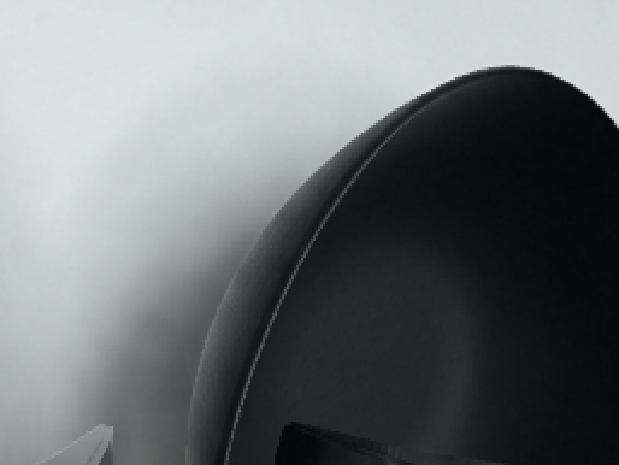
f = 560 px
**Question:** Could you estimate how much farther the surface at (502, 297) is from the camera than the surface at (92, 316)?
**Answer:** Approx. 0.063 m

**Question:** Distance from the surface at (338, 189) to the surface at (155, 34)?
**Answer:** Approx. 0.087 m

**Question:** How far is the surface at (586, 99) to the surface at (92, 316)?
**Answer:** Approx. 0.142 m

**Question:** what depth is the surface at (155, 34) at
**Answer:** Approx. 0.148 m

